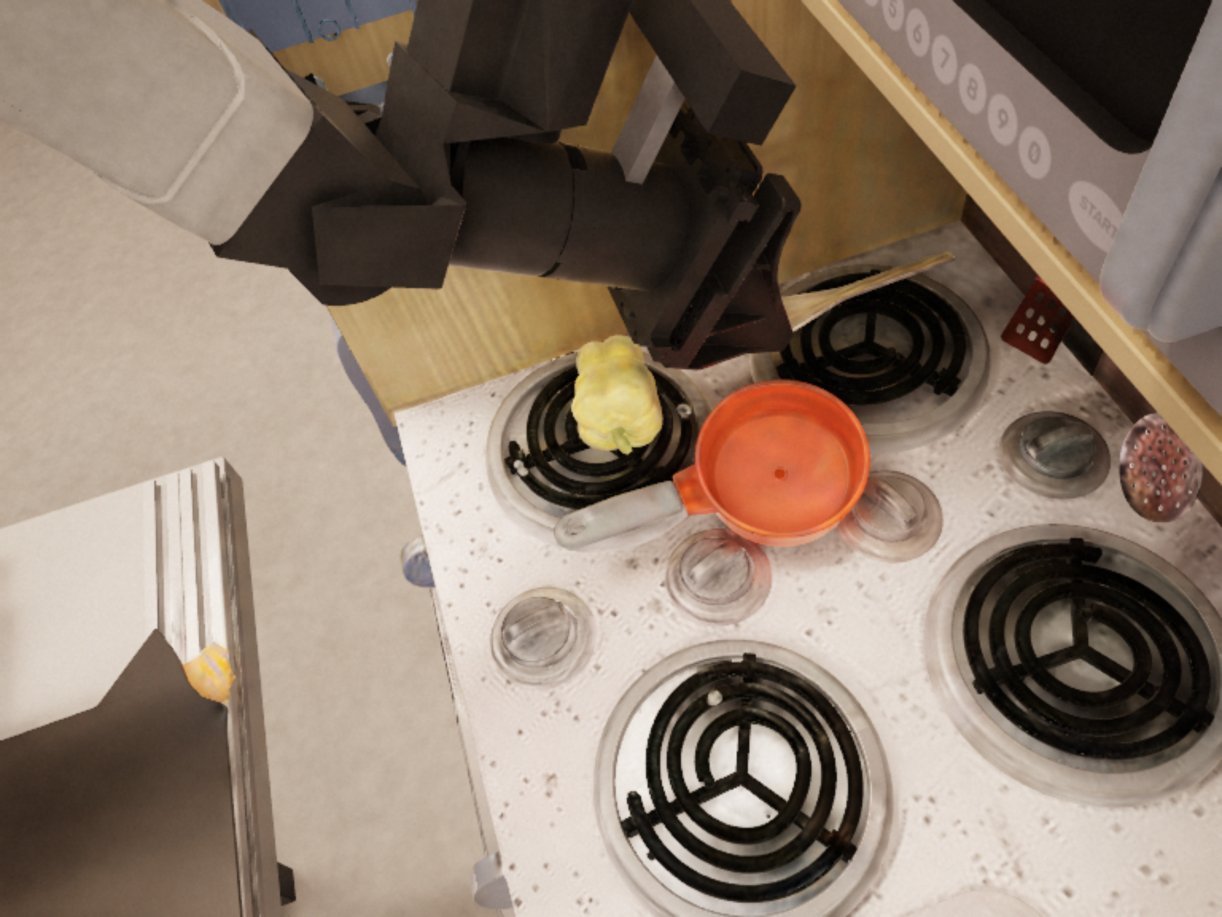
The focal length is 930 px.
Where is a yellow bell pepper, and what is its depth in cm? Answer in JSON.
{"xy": [611, 378], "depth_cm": 48.3}
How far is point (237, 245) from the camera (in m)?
0.301
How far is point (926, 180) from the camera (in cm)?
56.7
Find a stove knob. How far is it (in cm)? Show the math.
Position in the image: (522, 632)
Opposite edges: (501, 632), (574, 632)
Size in the image = 574 - 501 = 73 px
True size ≈ 3.6 cm
Depth = focal length × true size / size in the image = 930 × 3.6 / 73 = 45.9 cm
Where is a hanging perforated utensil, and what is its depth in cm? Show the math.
Position in the image: (1015, 341)
Opposite edges: (1018, 307), (1064, 334)
Size in the image = √((1064 - 1018)² + (334 - 307)²) = 53 px
True size ≈ 2.7 cm
Depth = focal length × true size / size in the image = 930 × 2.7 / 53 = 47.4 cm
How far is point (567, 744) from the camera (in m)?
0.446
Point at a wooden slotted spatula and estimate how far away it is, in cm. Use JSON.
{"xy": [821, 303], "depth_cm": 50.7}
